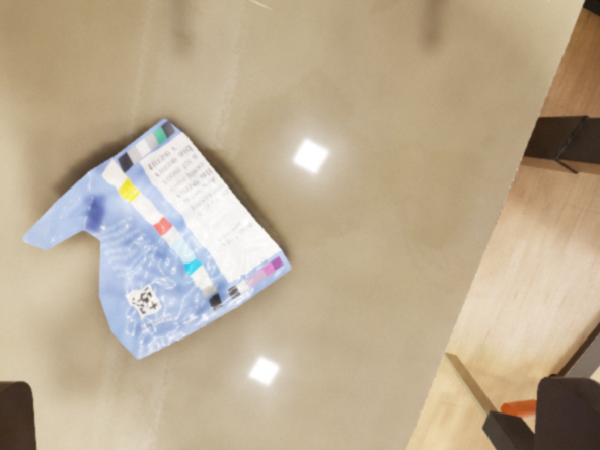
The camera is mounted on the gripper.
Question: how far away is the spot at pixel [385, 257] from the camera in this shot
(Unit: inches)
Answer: Looking through the camera, the spot at pixel [385, 257] is about 6.5 in away.

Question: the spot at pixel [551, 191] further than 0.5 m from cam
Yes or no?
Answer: Yes.

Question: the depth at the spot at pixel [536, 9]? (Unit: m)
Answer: From the viewpoint of this photo, the spot at pixel [536, 9] is 0.144 m away.

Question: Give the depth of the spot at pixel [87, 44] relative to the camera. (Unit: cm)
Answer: The spot at pixel [87, 44] has a depth from the camera of 14.1 cm.

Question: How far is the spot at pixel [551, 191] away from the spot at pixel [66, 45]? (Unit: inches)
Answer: The straight-line distance between the spot at pixel [551, 191] and the spot at pixel [66, 45] is 49.2 in.

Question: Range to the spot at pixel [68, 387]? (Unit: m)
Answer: The estimated depth of the spot at pixel [68, 387] from the camera is 0.175 m.

